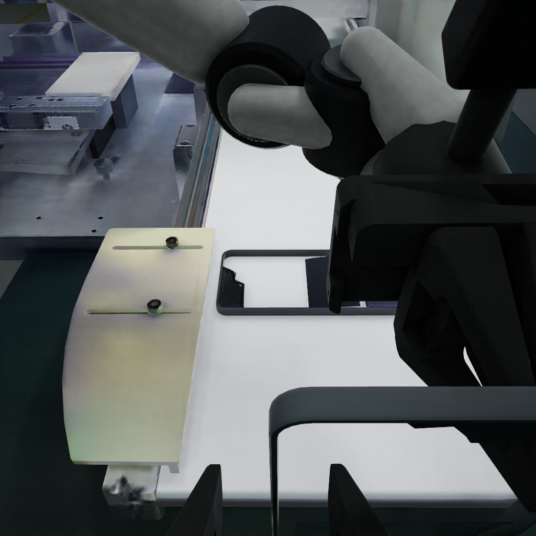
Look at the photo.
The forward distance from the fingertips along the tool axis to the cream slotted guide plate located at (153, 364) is 18.2 centimetres.
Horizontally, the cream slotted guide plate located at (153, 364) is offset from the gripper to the left.
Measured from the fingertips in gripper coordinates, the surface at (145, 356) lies 8.6 centimetres to the left, 9.9 centimetres down and 18.9 centimetres forward.
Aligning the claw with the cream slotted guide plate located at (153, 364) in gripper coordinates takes 7.9 centimetres to the left and 10.1 centimetres down.
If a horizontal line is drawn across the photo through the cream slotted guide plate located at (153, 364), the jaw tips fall below it.
